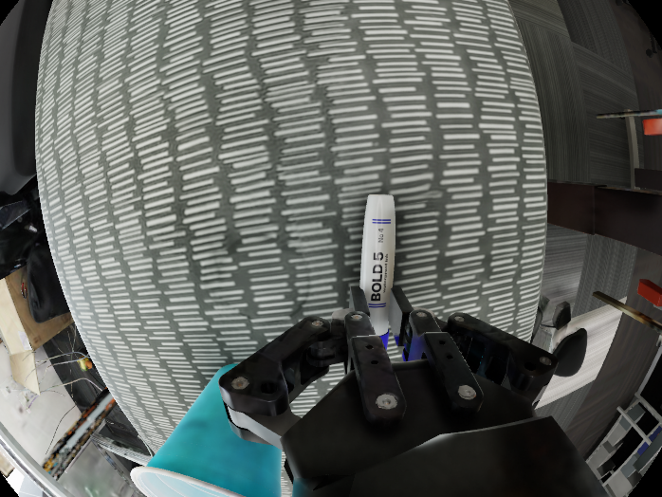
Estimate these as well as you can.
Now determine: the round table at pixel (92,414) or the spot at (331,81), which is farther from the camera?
round table at pixel (92,414)
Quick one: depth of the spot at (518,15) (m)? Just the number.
0.553
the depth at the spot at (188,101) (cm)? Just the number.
14.5
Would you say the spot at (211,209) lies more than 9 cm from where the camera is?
Yep.
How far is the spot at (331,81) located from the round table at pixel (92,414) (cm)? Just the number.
85.3
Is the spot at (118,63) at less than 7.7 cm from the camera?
Nope.
